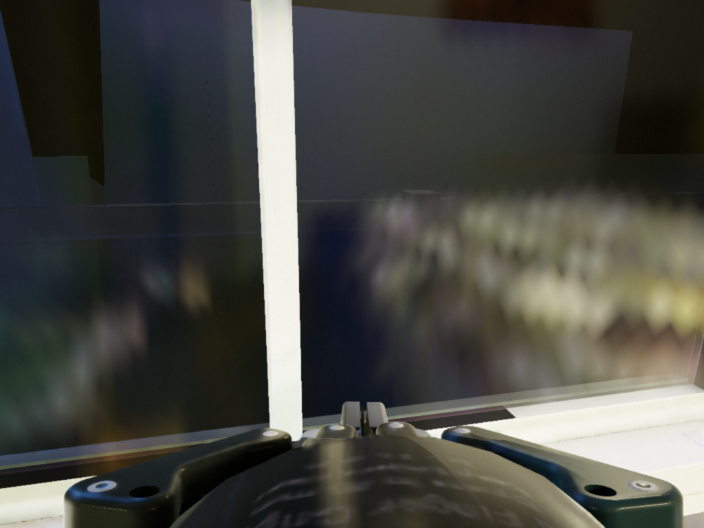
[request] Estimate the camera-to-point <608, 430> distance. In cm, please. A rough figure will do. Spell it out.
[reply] Twenty-eight centimetres.
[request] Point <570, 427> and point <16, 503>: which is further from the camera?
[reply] Point <570, 427>.
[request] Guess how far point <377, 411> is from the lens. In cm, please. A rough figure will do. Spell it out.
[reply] Eighteen centimetres.
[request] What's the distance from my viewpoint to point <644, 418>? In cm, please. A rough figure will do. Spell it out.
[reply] Twenty-nine centimetres.
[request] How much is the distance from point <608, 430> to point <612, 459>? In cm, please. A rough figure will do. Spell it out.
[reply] Three centimetres.
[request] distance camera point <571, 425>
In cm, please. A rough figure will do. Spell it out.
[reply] Twenty-seven centimetres.
